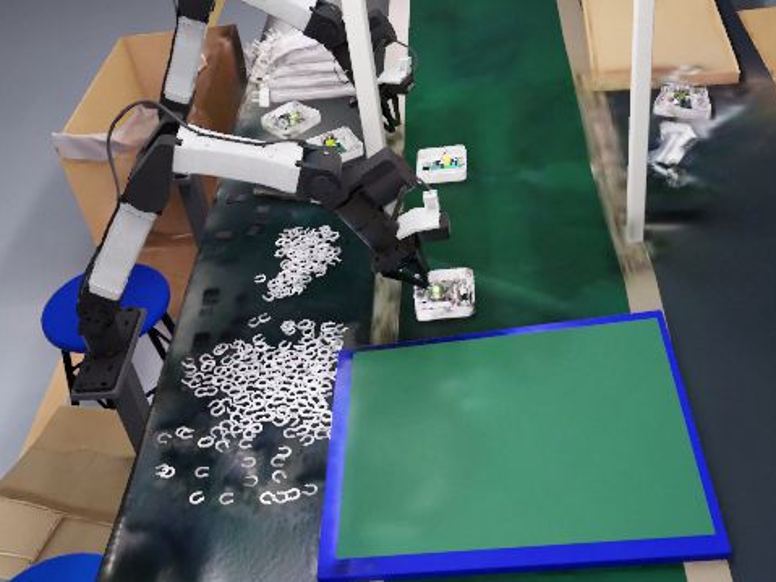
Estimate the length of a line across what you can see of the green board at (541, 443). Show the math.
Actual span ≈ 51.5 cm
Edge pixels: (327, 457), (697, 434)
Span in pixels = √((697 - 327)² + (457 - 434)²) = 371 px
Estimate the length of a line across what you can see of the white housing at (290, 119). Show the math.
Actual span ≈ 11.5 cm
Edge pixels: (268, 131), (313, 108)
Span in pixels = √((313 - 268)² + (131 - 108)²) = 51 px
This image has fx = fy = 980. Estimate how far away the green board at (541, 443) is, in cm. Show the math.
Distance from the camera = focal length × actual span / span in pixels = 980 × 51.5 / 371 = 136.0 cm
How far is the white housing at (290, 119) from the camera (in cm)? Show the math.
Distance from the camera = focal length × actual span / span in pixels = 980 × 11.5 / 51 = 221.0 cm
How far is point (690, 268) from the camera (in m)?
1.631
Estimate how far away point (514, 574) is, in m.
1.238
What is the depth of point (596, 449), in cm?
134.5
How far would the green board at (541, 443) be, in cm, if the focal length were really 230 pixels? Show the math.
Distance from the camera = focal length × actual span / span in pixels = 230 × 51.5 / 371 = 31.9 cm
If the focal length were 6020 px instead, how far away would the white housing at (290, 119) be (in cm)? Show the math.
Distance from the camera = focal length × actual span / span in pixels = 6020 × 11.5 / 51 = 1357.5 cm
